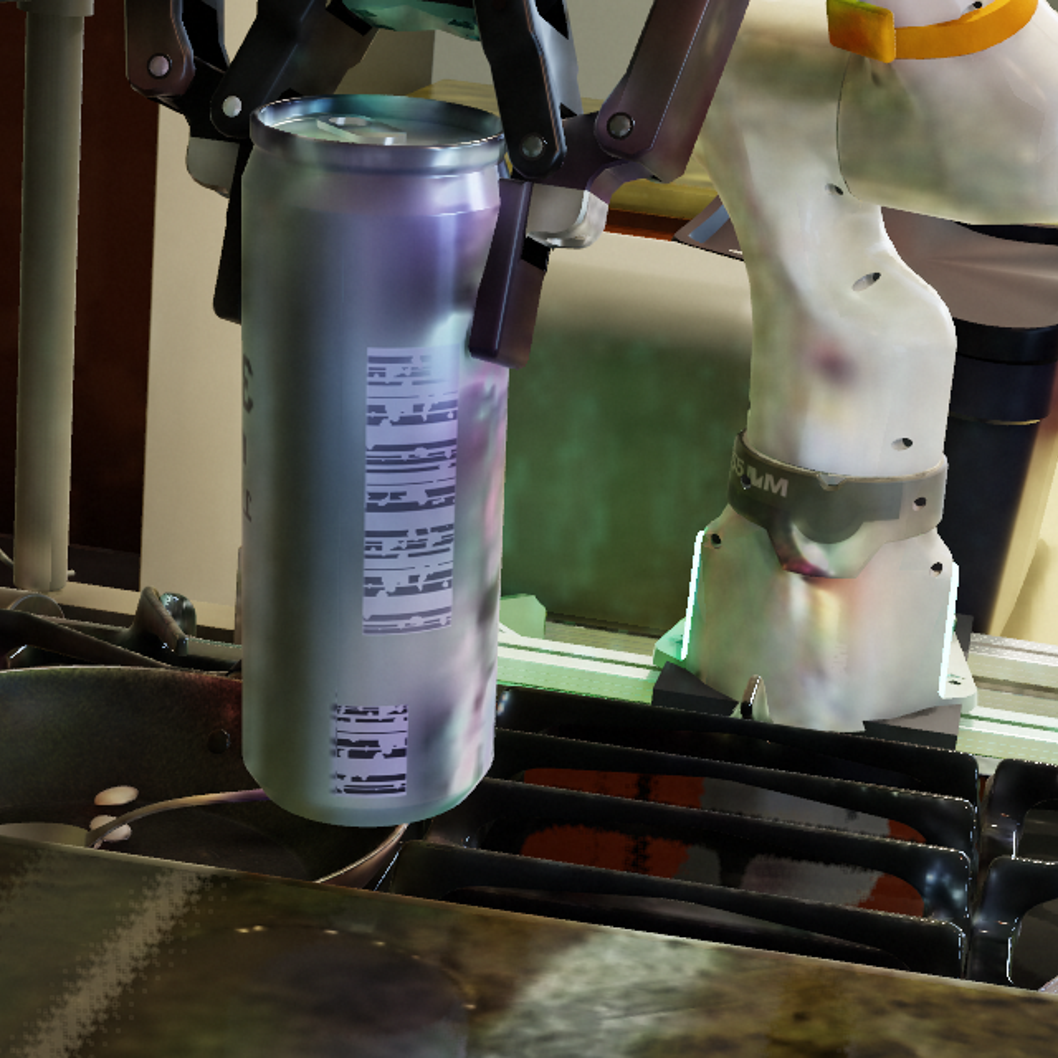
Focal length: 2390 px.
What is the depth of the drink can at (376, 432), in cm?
52.6
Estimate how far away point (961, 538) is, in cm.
148.5
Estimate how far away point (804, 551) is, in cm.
128.0
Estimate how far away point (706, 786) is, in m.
1.072
